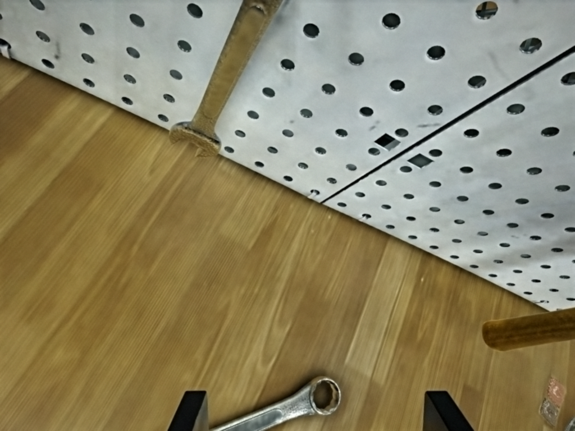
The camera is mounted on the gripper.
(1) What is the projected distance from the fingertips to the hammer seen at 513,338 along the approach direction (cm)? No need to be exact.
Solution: Still 13 cm.
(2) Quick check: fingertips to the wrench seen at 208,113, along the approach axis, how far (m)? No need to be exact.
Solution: 0.07 m.
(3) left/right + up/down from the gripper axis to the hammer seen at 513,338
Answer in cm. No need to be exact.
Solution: Shift 15 cm to the right and 4 cm down.
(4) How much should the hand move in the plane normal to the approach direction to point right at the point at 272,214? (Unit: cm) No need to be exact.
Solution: To center the point at 272,214 on the tool axis, the gripper moves 2 cm to the left and 5 cm up.
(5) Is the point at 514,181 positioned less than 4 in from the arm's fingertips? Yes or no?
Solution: no
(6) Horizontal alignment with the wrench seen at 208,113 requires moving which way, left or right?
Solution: left
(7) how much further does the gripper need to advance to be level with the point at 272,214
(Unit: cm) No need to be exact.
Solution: Roughly 17 cm ahead of the tips.
